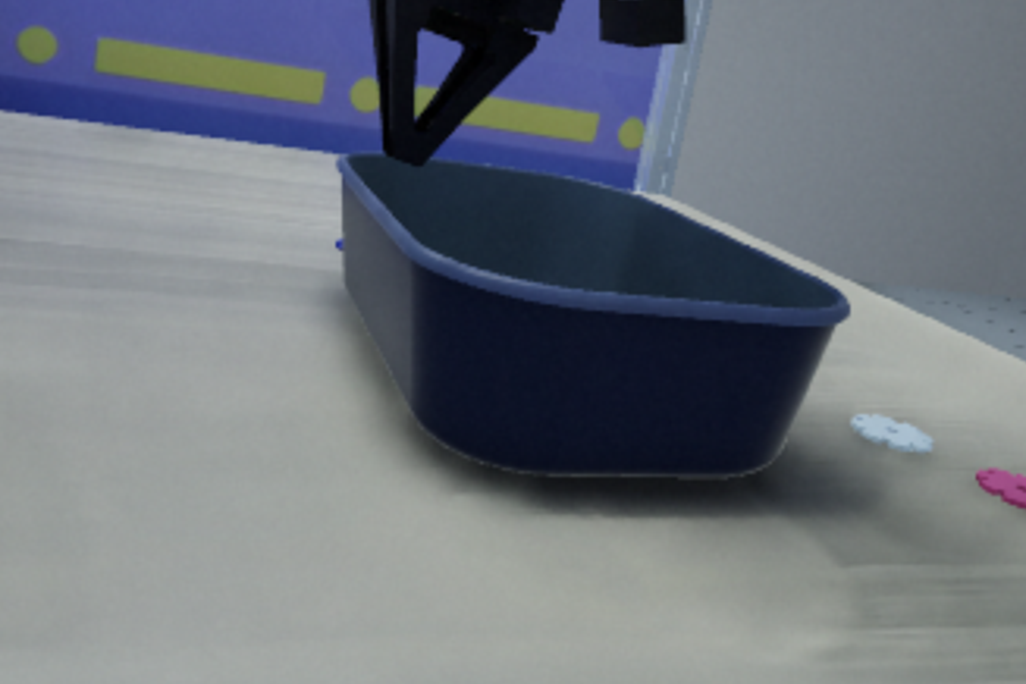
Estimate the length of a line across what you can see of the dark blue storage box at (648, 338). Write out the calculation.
True size ≈ 19.0 cm
Opposite edges: (352, 296), (821, 363)
Size in the image = √((821 - 352)² + (363 - 296)²) = 474 px
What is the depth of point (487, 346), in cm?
29.2
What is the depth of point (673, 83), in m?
1.054
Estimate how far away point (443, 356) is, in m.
0.302
